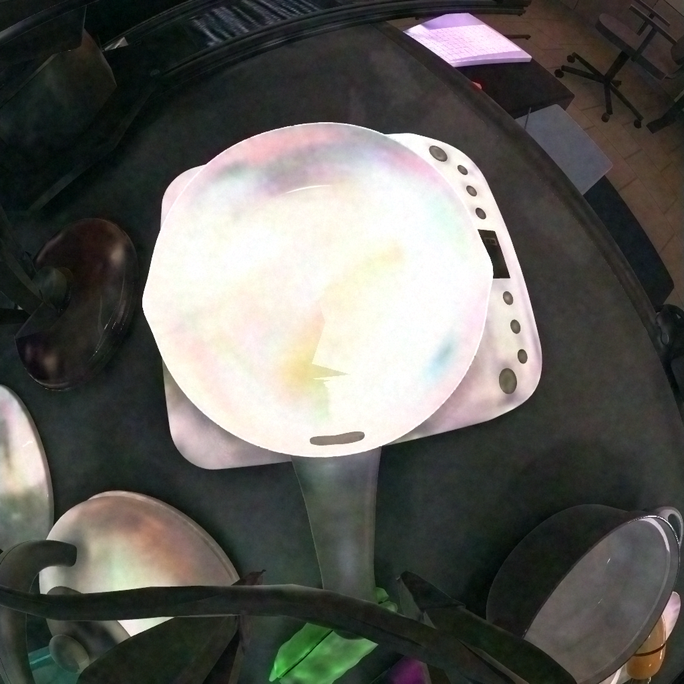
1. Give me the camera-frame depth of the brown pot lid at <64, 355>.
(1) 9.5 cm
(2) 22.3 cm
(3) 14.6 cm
3
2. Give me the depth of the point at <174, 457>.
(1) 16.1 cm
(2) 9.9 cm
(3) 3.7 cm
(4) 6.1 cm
1
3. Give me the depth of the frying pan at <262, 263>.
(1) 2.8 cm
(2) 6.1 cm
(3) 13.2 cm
3
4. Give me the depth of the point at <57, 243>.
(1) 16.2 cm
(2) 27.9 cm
1
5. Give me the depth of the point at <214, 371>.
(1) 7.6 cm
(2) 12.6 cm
2
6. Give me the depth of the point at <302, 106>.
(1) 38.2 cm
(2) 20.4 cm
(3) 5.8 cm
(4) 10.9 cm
2
